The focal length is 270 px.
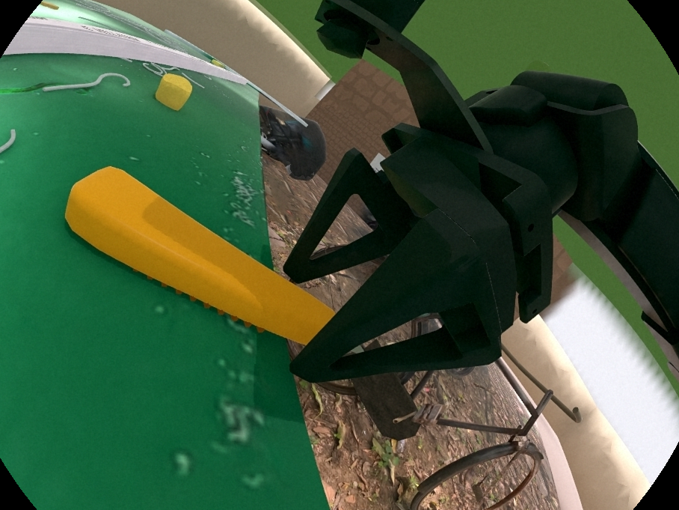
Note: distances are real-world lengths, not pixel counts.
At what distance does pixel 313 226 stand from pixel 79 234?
0.110 m

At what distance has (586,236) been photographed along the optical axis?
0.130 m

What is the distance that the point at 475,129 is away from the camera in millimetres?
71

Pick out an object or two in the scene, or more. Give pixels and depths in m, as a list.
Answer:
- long white trim profile (161, 53): 0.302 m
- yellow utility knife (182, 259): 0.083 m

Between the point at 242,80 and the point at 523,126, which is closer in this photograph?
the point at 523,126

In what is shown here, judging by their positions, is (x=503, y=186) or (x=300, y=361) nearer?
(x=503, y=186)

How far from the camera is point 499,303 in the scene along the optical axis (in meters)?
0.065

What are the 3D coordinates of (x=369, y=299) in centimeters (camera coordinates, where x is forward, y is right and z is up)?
(7.3, 0.8, -1.2)

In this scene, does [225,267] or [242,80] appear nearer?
[225,267]

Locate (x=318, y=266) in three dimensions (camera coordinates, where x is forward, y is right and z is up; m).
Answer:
(0.154, -0.012, -0.006)

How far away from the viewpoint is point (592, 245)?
134 millimetres

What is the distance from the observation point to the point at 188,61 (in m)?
0.422

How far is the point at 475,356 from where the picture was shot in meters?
0.084

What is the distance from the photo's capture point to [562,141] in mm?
75

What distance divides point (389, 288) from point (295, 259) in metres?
0.088

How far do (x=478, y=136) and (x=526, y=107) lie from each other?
3.4cm

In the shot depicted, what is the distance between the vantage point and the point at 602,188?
0.076 m

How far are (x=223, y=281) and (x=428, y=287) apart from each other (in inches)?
2.80
